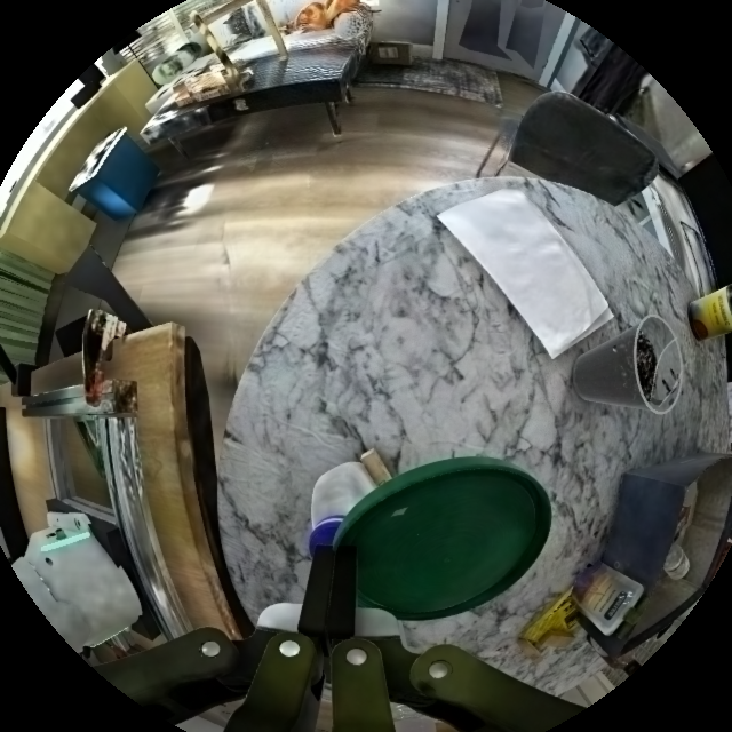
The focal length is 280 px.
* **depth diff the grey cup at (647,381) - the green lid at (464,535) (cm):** 10.1
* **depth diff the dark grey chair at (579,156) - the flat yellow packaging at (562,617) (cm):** 23.8
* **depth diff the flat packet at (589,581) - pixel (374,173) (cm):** -95.0
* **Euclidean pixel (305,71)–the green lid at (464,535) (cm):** 172.1
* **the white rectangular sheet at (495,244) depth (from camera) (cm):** 30.3
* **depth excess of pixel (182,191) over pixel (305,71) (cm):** 43.4
